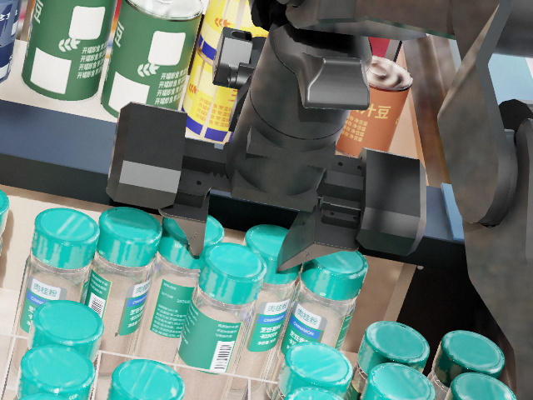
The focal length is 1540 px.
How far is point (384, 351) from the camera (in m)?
0.928
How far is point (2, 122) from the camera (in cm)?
101.6
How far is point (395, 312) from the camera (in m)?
1.081
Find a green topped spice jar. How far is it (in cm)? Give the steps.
Pixel: (234, 299)
Edges: (204, 369), (240, 244)
Apparent size = √((240 − 204)² + (369 − 244)²) = 130 px
Actual size ≈ 8.4 cm
Depth = focal length × actual size ÷ apparent size = 1540 × 8.4 ÷ 130 = 99.5 cm
